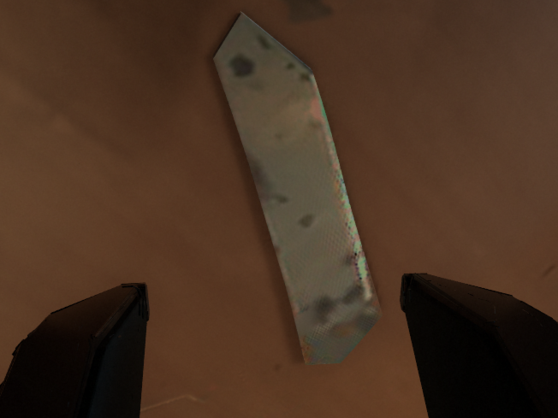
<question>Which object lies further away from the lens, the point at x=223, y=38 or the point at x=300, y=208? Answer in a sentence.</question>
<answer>The point at x=300, y=208 is the more distant one.</answer>
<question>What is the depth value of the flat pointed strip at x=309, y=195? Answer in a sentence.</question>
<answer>It's 143 millimeters away.</answer>
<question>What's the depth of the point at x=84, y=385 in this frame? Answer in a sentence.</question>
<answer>It's roughly 63 millimeters from the lens.</answer>
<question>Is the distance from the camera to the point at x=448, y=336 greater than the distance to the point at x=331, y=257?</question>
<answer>No.</answer>
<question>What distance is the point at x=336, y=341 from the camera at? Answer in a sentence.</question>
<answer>The depth is 168 millimeters.</answer>
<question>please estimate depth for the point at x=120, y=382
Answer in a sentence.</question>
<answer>It's about 76 millimeters away.</answer>
